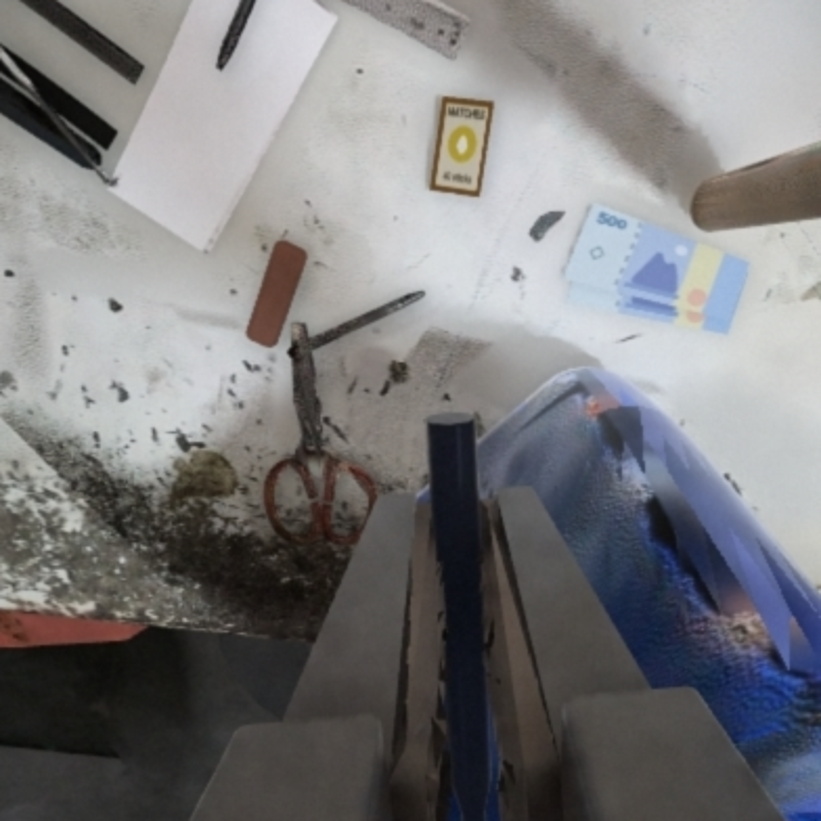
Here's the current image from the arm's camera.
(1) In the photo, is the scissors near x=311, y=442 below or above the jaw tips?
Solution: Above
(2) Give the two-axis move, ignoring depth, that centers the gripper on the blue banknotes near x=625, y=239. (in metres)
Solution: 0.138 m to the right, then 0.041 m up
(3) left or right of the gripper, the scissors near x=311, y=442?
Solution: Left
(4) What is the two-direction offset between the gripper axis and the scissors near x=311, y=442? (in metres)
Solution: 0.112 m to the left, then 0.118 m down
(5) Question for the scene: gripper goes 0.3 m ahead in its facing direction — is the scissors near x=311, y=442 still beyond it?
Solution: Yes
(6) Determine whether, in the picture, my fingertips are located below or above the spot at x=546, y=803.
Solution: Above
